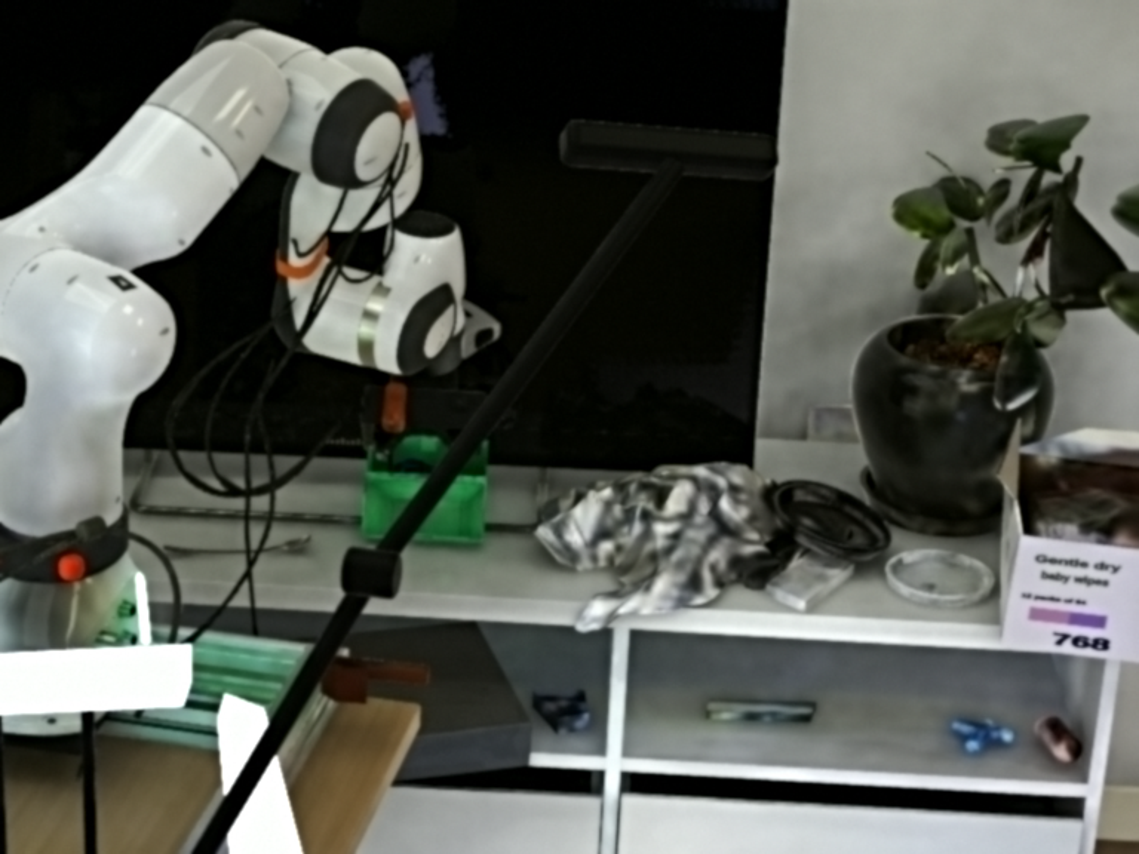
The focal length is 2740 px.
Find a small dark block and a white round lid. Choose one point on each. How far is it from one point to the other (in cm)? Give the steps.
Small dark block: at (574, 710), depth: about 308.0 cm
White round lid: at (960, 589), depth: about 301.9 cm
Difference in the image plane: about 44.7 cm
Depth difference = 308.0 - 301.9 = 6.1 cm
Straight-line distance = sqrt(difference in the image plane^2 + depth difference^2) = sqrt(44.7^2 + 6.1^2) = 45.1 cm
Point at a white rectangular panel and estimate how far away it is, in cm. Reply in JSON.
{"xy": [165, 678], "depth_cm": 203.0}
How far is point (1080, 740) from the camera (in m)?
3.091
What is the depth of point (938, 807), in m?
3.501
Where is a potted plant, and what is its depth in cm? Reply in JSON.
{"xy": [909, 409], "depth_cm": 306.9}
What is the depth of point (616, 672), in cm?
298.9
